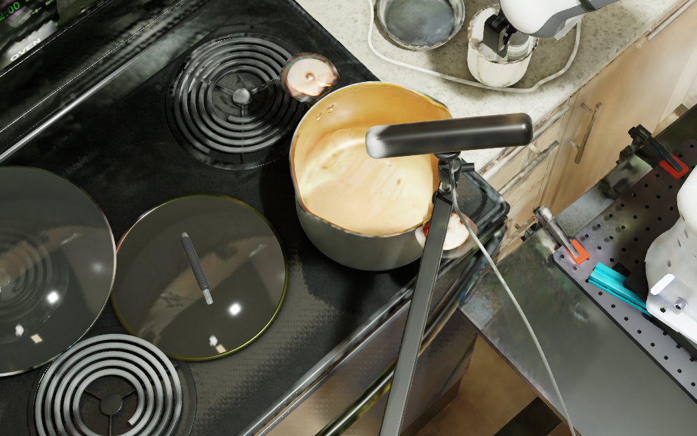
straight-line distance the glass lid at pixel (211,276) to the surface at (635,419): 62cm
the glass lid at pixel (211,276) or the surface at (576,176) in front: the glass lid at pixel (211,276)
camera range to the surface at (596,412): 176cm
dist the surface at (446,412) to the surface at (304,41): 103cm
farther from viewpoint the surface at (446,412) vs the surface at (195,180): the surface at (446,412)
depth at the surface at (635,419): 176cm
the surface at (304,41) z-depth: 192cm
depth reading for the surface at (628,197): 189cm
